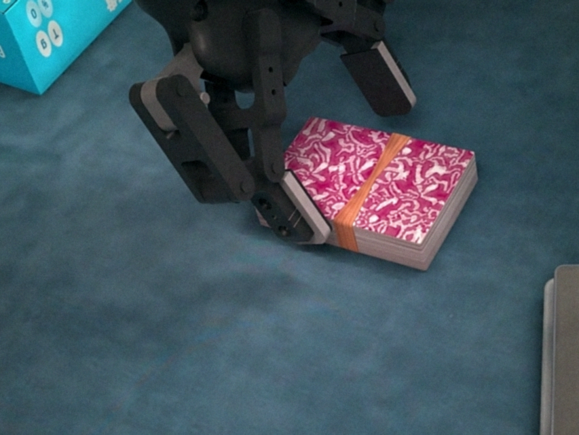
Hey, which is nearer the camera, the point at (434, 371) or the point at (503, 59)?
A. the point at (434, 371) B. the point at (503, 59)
A

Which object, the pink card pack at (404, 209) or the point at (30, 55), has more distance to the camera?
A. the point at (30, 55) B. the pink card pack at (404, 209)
A

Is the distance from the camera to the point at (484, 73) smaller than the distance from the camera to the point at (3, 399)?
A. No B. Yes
A

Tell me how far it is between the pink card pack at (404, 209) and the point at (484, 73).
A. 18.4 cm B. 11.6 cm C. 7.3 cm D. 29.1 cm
B

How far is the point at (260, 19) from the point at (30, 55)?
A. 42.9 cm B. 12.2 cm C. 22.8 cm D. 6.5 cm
C

